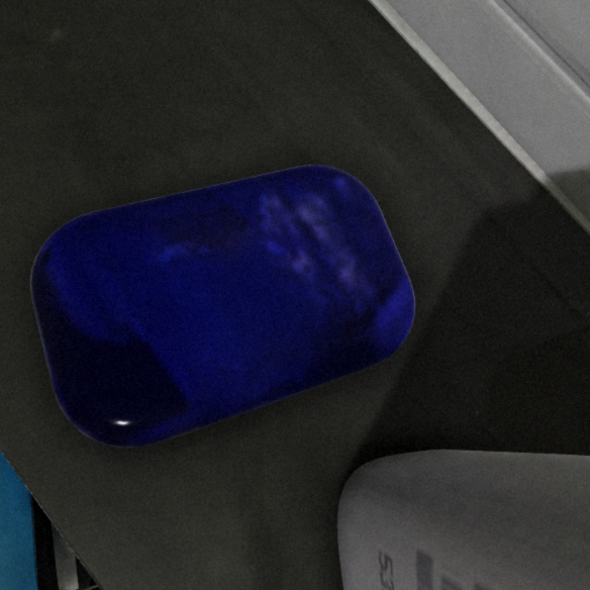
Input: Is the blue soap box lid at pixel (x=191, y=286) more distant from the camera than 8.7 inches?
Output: Nope.
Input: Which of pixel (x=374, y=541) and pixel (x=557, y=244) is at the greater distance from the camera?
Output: Pixel (x=557, y=244).
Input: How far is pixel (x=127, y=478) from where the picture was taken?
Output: Roughly 4.8 inches.
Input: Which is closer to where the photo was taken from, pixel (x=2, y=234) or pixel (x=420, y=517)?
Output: Pixel (x=420, y=517).
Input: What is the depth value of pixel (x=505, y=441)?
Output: Roughly 5.6 inches.
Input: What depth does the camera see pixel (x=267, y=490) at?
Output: Roughly 5.0 inches.
